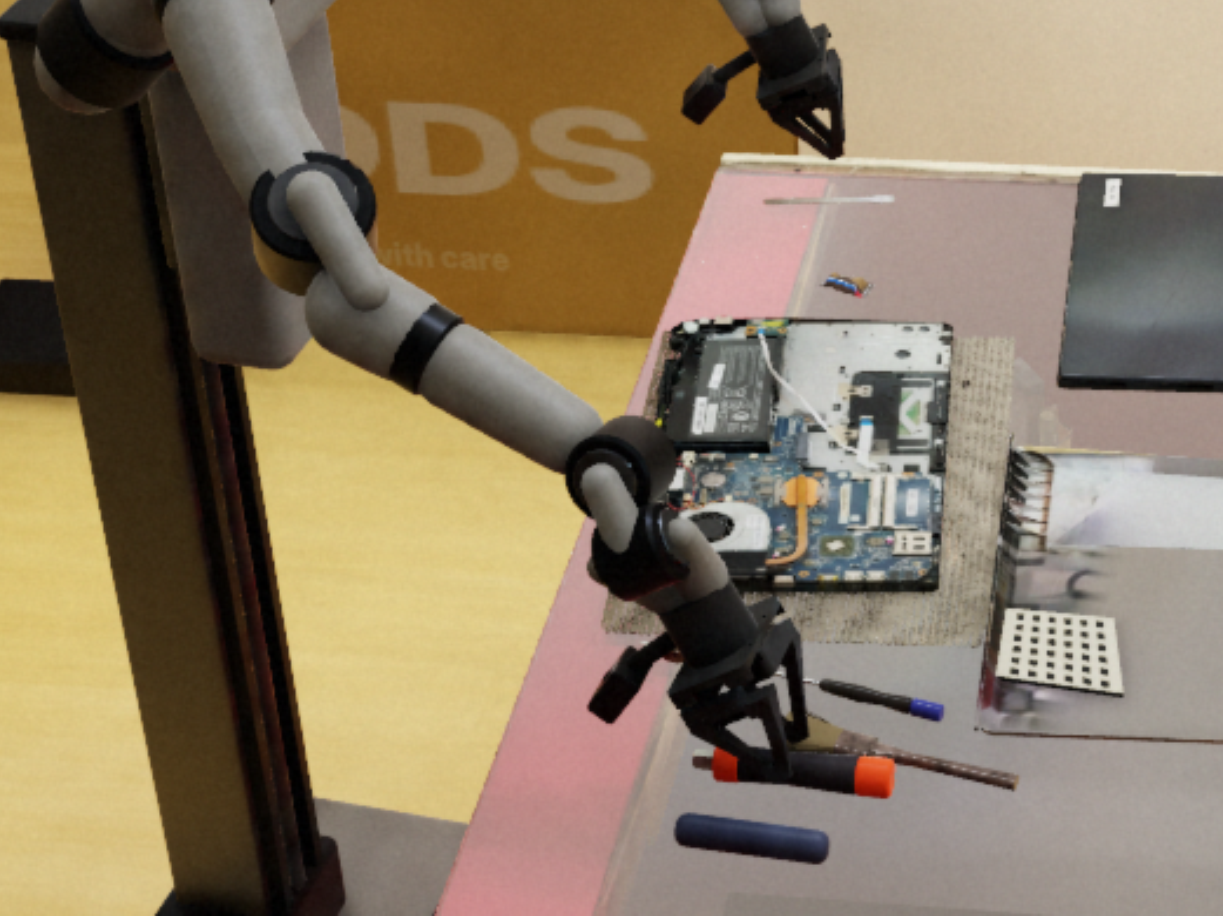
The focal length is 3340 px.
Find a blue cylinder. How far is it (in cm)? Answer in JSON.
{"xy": [749, 842], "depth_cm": 232.1}
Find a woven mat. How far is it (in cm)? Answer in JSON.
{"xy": [968, 480], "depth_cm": 271.0}
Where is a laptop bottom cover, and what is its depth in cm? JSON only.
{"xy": [1181, 600], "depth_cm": 256.4}
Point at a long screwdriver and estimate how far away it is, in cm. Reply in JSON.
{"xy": [937, 712], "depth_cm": 244.5}
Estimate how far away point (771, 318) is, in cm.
290.9
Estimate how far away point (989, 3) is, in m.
4.190
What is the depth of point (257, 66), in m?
2.369
